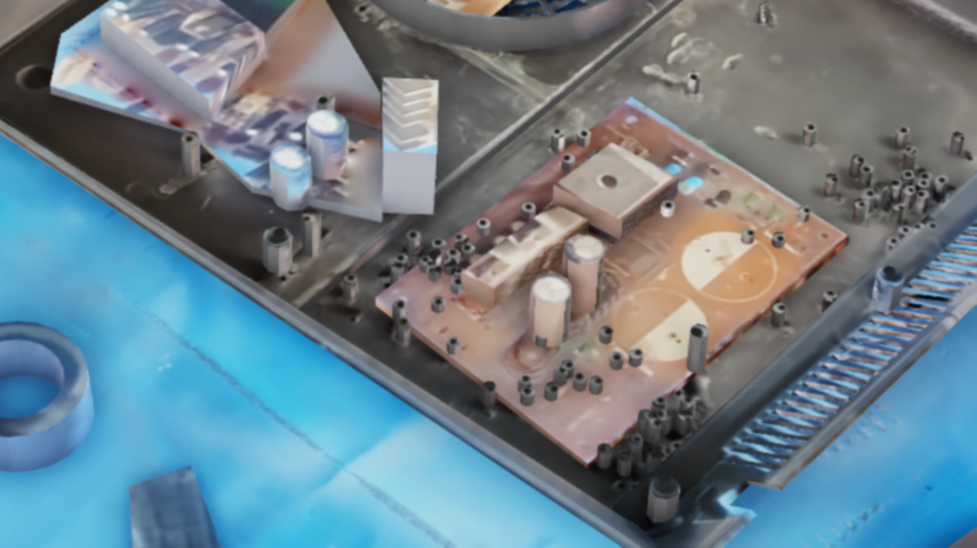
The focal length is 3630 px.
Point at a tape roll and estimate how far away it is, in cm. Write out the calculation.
Position in the image: (67, 432)
Opposite edges: (3, 322), (27, 470)
Size in the image = sqrt((27 - 3)^2 + (470 - 322)^2) = 150 px
Physical size: about 5.3 cm
Distance from the camera = focal length * physical size / size in the image = 3630 * 5.3 / 150 = 128.3 cm
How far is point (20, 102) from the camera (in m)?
1.306
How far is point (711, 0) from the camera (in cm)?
135.0
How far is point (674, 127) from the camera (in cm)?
130.0
